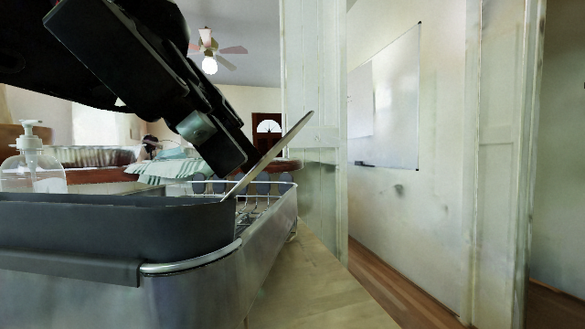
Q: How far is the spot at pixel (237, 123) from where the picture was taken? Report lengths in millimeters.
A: 177
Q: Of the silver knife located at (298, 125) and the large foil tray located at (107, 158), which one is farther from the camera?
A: large foil tray
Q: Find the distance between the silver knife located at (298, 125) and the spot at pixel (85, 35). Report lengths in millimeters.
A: 122
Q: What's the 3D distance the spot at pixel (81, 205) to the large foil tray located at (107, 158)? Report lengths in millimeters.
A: 624
